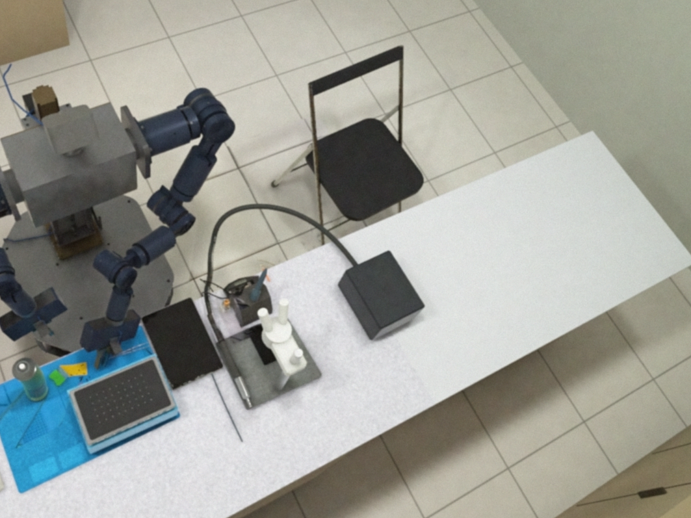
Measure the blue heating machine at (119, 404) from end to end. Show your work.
Actual size ≈ 25.2 cm
Edges: (78, 421), (168, 384)
Apparent size = √((168 − 78)² + (421 − 384)²) = 97 px
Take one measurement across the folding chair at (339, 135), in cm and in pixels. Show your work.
Actual size ≈ 59.1 cm
Edges: (330, 73), (353, 220)
Apparent size = √((353 − 330)² + (220 − 73)²) = 149 px
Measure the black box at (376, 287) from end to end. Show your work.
Actual size ≈ 22.8 cm
Edges: (361, 262), (399, 326)
Apparent size = √((399 − 361)² + (326 − 262)²) = 74 px
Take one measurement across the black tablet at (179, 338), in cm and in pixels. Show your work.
Actual size ≈ 24.4 cm
Edges: (165, 306), (198, 380)
Apparent size = √((198 − 165)² + (380 − 306)²) = 81 px
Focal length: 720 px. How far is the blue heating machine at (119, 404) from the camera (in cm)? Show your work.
Distance = focal length × actual size ÷ apparent size = 720 × 25.2 ÷ 97 = 187.1 cm
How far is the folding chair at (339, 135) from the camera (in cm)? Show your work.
Distance = focal length × actual size ÷ apparent size = 720 × 59.1 ÷ 149 = 285.6 cm
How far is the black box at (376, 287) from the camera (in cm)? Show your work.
Distance = focal length × actual size ÷ apparent size = 720 × 22.8 ÷ 74 = 221.8 cm
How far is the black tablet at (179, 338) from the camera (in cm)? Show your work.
Distance = focal length × actual size ÷ apparent size = 720 × 24.4 ÷ 81 = 216.9 cm
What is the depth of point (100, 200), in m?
1.960
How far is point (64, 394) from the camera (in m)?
2.034
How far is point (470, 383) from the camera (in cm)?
222.5
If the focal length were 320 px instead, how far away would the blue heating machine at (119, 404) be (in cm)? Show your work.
Distance = focal length × actual size ÷ apparent size = 320 × 25.2 ÷ 97 = 83.1 cm
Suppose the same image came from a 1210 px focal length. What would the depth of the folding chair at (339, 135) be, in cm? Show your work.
Distance = focal length × actual size ÷ apparent size = 1210 × 59.1 ÷ 149 = 479.9 cm
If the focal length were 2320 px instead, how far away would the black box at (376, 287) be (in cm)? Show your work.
Distance = focal length × actual size ÷ apparent size = 2320 × 22.8 ÷ 74 = 714.8 cm
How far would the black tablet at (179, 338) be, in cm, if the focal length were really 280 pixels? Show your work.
Distance = focal length × actual size ÷ apparent size = 280 × 24.4 ÷ 81 = 84.3 cm
